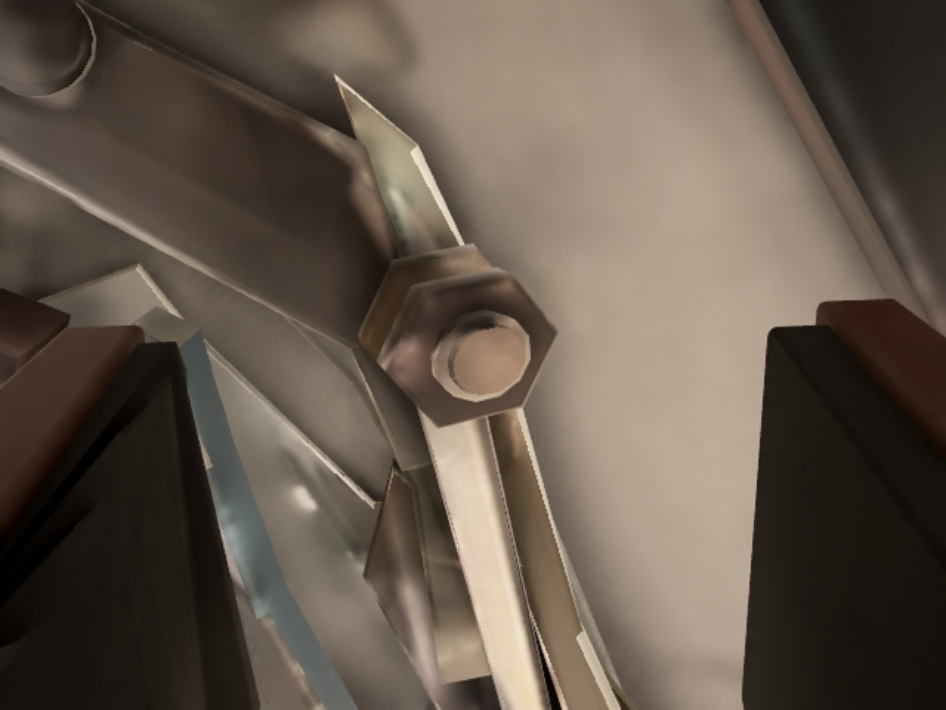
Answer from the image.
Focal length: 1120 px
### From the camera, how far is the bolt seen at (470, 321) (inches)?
~4.0 in.

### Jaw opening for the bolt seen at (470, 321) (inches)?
~0.6 in.

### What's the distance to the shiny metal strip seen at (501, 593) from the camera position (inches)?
~5.1 in.

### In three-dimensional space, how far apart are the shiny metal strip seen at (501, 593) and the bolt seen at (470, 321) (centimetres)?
~4.2 cm.

